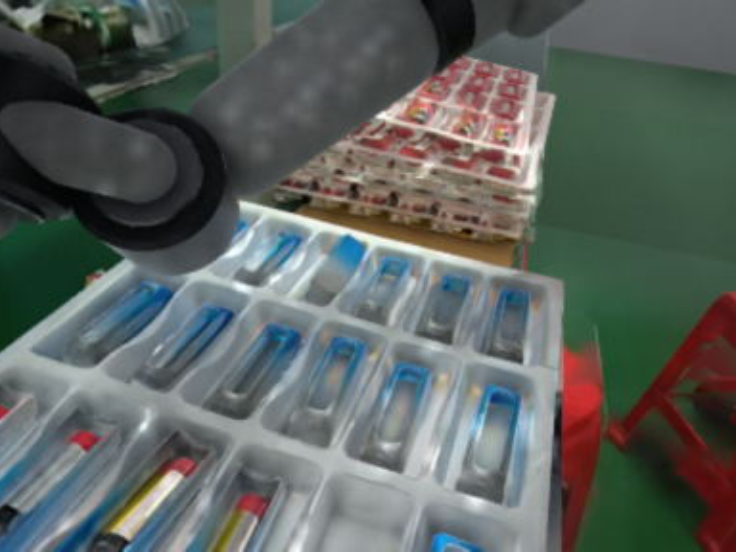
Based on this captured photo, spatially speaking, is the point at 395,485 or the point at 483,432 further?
the point at 483,432

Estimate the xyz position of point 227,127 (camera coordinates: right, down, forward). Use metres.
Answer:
(-0.060, -0.064, 0.248)

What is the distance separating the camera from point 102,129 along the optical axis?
0.219 meters

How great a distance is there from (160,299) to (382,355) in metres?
0.157

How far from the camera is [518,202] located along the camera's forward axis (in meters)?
0.630

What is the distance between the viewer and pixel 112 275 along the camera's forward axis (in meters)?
0.408

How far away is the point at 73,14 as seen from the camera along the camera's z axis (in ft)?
3.464

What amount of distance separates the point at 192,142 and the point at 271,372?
0.505 feet

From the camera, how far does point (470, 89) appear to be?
762 millimetres

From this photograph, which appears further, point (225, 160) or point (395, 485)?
point (395, 485)

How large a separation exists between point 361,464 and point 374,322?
131 mm

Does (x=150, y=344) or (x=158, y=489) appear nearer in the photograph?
(x=158, y=489)

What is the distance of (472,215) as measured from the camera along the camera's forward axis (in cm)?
65.6

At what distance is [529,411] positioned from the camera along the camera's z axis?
13.50 inches

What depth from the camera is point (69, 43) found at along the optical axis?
1.046 m

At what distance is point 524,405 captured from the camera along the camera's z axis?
0.362 m

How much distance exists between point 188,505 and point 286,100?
20.3cm

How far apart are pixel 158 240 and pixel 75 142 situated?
0.046m

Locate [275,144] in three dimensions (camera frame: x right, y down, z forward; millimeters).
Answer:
(-41, -58, 256)

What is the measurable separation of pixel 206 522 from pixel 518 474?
164mm

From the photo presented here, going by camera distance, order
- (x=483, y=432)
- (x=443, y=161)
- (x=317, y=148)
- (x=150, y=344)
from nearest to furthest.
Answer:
(x=317, y=148) < (x=483, y=432) < (x=150, y=344) < (x=443, y=161)

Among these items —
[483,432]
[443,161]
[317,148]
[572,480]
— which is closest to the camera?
[317,148]

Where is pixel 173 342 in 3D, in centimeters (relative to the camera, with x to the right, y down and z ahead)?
(-12.4, 4.2, 37.0)
